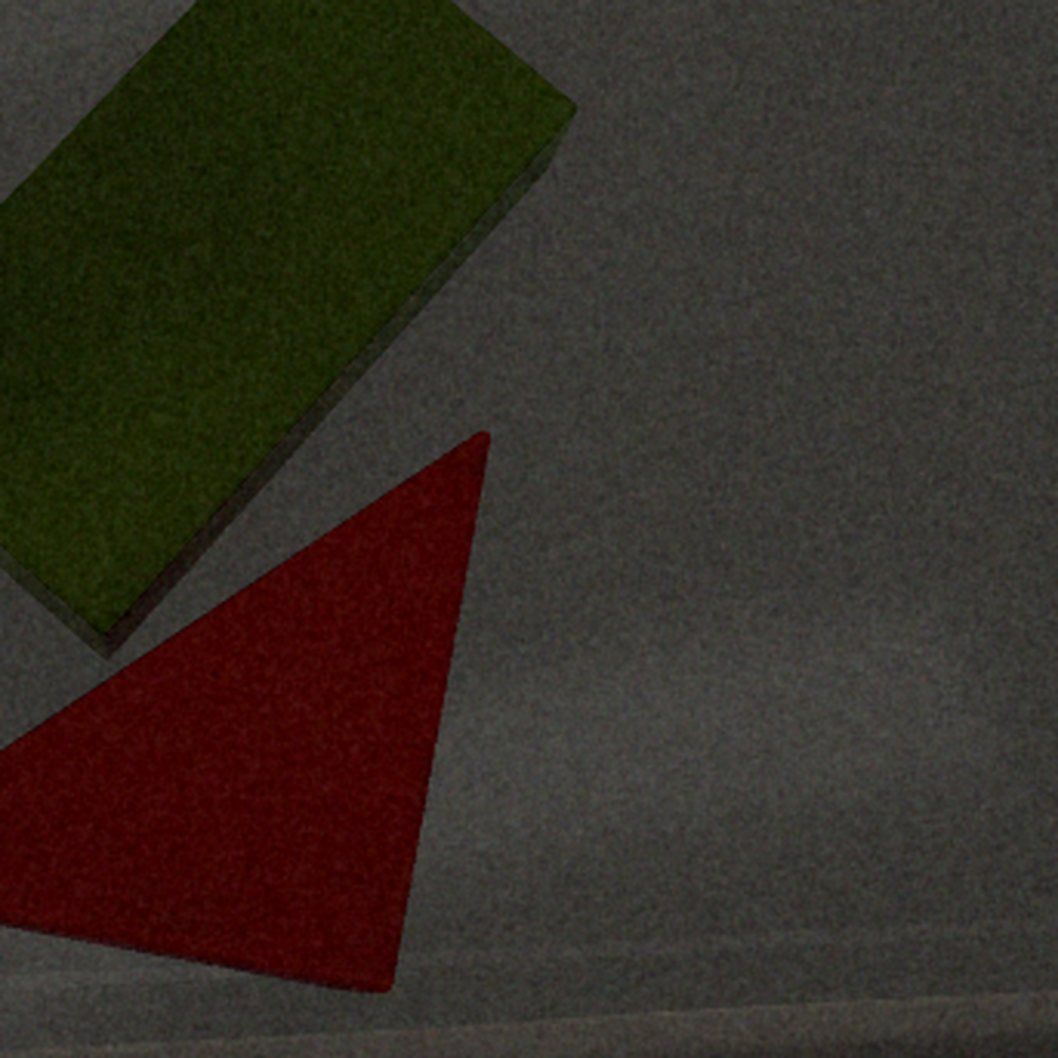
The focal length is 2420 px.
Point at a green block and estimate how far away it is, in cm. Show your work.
Location: (72, 442)
Edges: (64, 136), (348, 389)
Span in pixels = √((348 − 64)² + (389 − 136)²) = 380 px
Physical span ≈ 2.6 cm
Distance from the camera = focal length × physical span / span in pixels = 2420 × 2.6 / 380 = 16.6 cm
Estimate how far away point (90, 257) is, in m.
0.166
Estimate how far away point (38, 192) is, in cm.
16.7
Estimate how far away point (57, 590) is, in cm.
16.0
